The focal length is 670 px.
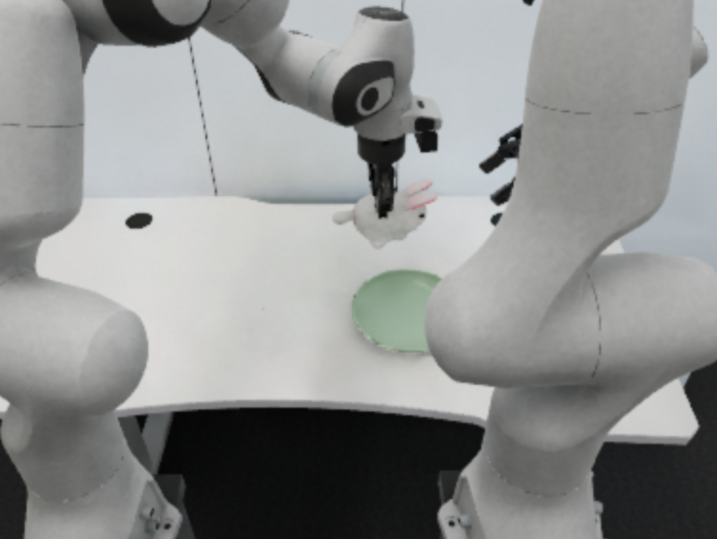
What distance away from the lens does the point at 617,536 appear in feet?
5.573

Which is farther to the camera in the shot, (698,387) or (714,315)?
(698,387)

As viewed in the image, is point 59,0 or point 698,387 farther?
point 698,387

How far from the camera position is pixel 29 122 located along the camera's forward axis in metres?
0.495

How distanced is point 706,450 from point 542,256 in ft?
5.421

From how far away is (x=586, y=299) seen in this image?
54.9 centimetres

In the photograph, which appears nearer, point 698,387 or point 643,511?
point 643,511

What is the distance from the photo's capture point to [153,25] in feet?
1.692

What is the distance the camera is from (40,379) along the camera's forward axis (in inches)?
20.62

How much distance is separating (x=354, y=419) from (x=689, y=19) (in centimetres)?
162.5

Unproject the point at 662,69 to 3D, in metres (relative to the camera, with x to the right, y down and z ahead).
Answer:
(0.199, -0.132, 0.457)

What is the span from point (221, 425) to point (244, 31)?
1.456m

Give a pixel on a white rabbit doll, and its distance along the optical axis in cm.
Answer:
[369,227], 110.9 cm

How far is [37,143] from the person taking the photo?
0.503 meters

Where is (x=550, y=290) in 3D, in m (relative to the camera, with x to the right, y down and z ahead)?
(0.145, 0.016, 0.524)

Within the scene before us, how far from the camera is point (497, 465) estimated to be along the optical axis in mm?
699

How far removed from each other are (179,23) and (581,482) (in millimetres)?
573

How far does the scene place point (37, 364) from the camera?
521 mm
